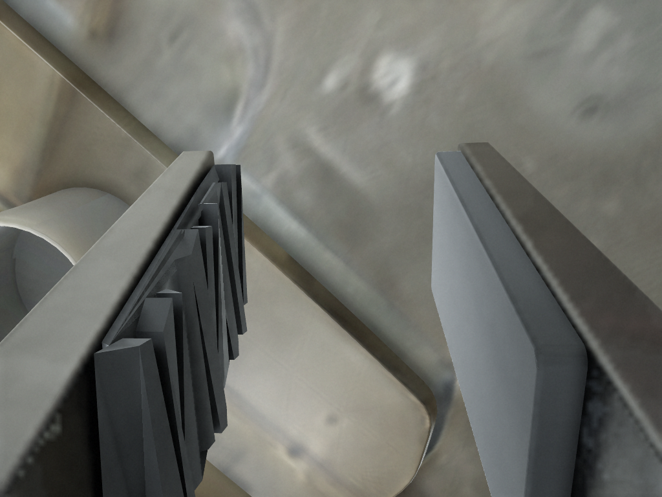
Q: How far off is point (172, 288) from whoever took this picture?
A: 55 mm.
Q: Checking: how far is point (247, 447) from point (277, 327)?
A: 43 mm.
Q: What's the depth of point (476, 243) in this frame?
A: 61 mm.
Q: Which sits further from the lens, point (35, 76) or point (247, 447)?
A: Point (247, 447).
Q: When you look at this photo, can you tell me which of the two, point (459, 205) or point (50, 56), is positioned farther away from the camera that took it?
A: Point (50, 56).
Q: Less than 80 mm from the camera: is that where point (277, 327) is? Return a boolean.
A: False
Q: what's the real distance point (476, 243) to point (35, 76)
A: 161 mm.
